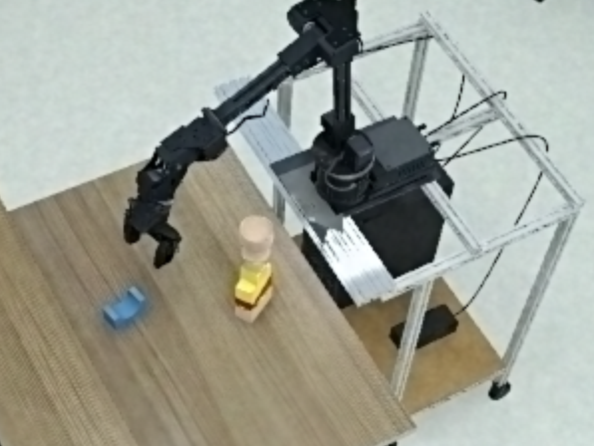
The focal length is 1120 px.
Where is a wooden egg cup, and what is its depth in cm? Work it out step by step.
Location: (258, 241)
Endpoints: (256, 215), (256, 264)
Size in the image = 264 - 215 = 49 px
Real size ~ 7.1 cm
Distance = focal length * real size / size in the image = 1120 * 7.1 / 49 = 162.3 cm
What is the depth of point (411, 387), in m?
2.327
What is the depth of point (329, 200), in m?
1.821
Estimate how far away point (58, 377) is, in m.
1.512
